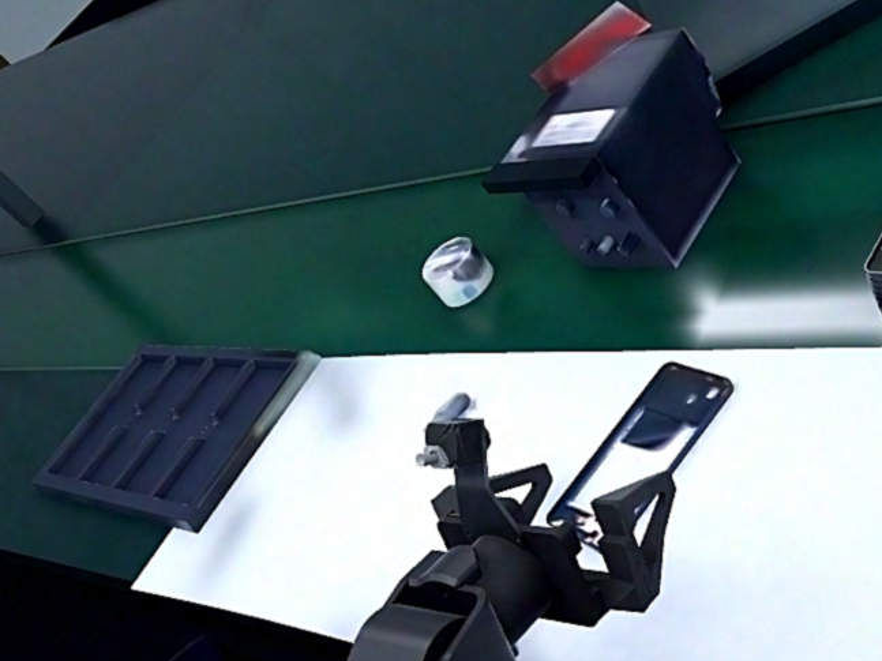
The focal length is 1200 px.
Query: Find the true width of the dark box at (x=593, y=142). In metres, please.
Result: 0.18
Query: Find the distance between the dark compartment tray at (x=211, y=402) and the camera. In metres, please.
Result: 1.38
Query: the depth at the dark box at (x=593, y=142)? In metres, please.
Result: 1.01
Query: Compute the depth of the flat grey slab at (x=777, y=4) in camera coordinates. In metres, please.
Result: 1.22
